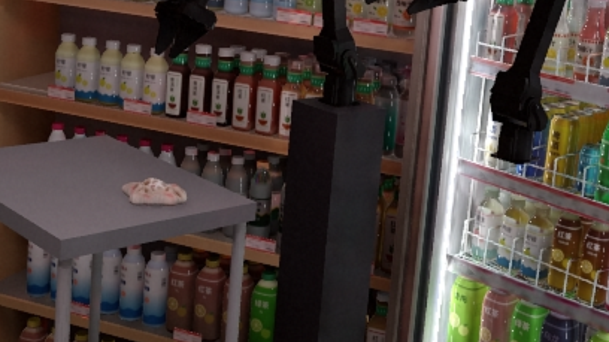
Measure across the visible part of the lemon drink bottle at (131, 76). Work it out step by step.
True size ≈ 14.7 cm
Endpoints: (130, 98), (133, 45)
Size in the image = sqrt((133 - 130)^2 + (98 - 45)^2) = 53 px
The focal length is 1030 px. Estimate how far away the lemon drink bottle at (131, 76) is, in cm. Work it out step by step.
Depth = focal length * true size / size in the image = 1030 * 14.7 / 53 = 285.7 cm
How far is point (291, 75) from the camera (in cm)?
268.4
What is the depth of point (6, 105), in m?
3.106
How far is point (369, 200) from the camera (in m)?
2.176
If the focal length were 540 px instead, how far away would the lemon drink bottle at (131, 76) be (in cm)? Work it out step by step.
Depth = focal length * true size / size in the image = 540 * 14.7 / 53 = 149.8 cm
